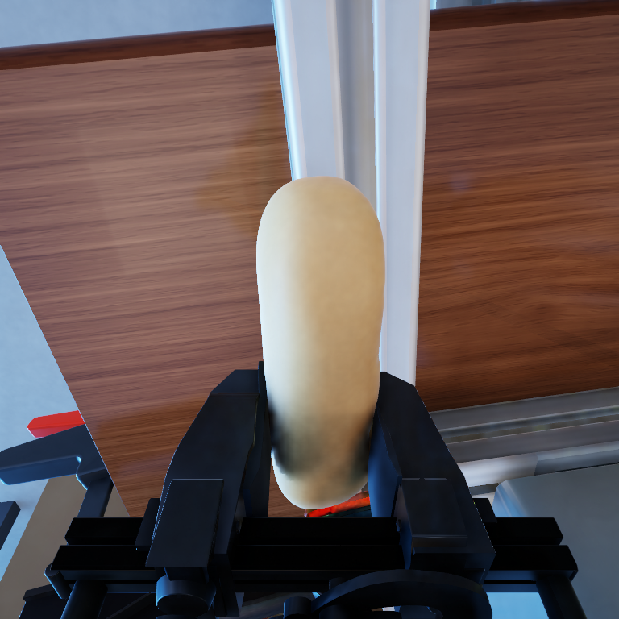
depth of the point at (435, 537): 77 millimeters
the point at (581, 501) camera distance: 198 millimeters
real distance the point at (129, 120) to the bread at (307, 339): 117 millimeters
